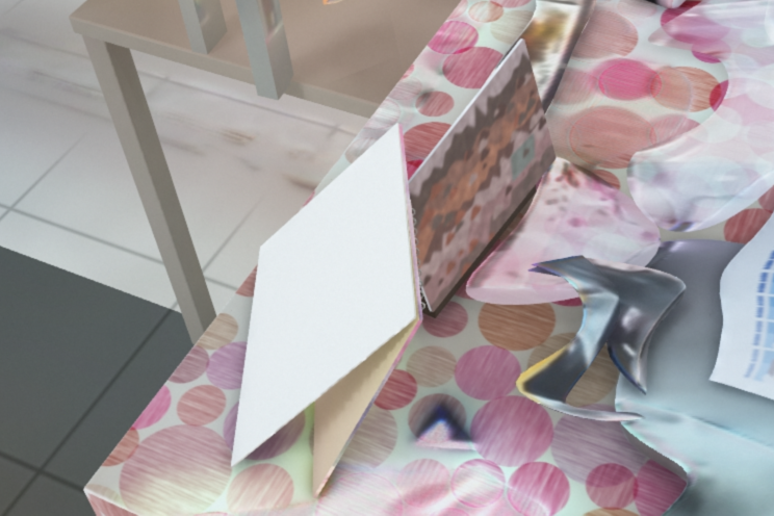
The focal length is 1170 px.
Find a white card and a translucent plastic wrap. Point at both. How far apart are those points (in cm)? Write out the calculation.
White card: pixel (333, 293), depth ≈ 76.7 cm
Translucent plastic wrap: pixel (703, 169), depth ≈ 95.2 cm
Gap in the image plane ≈ 28.6 cm
Depth gap = 95.2 - 76.7 = 18.5 cm
Straight-line distance = √(gap in the image plane² + depth gap²) = √(28.6² + 18.5²) = 34.1 cm
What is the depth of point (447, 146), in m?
0.822
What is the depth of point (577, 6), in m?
1.103
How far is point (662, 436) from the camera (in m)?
0.755
